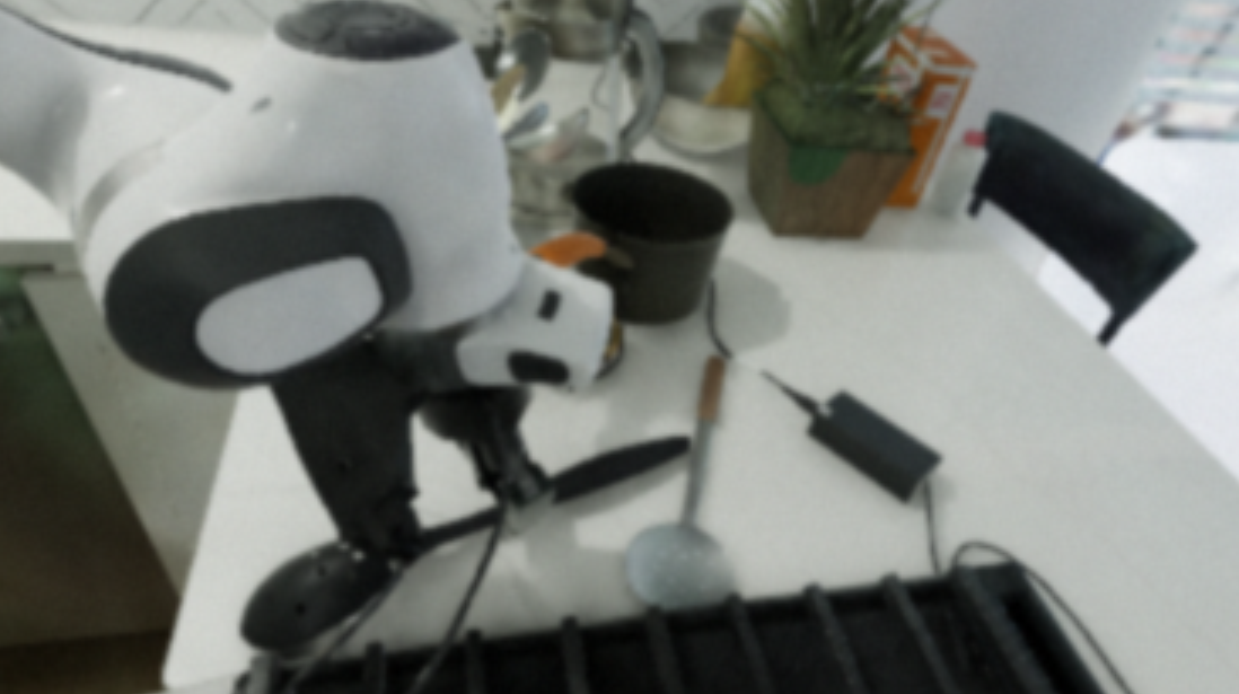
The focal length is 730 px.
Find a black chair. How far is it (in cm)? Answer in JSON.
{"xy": [1054, 177], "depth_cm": 123.5}
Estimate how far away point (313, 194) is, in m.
0.28
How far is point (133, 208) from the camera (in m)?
0.26
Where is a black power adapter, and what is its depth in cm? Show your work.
Position in the image: (858, 435)
Opposite edges: (820, 406), (924, 480)
Size in pixels = √((924 − 820)² + (480 − 406)²) = 128 px
True size ≈ 10.8 cm
Distance from the camera = focal length × true size ÷ size in pixels = 730 × 10.8 ÷ 128 = 61.6 cm
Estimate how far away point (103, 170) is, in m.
0.28
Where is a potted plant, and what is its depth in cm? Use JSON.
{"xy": [814, 143], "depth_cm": 86.1}
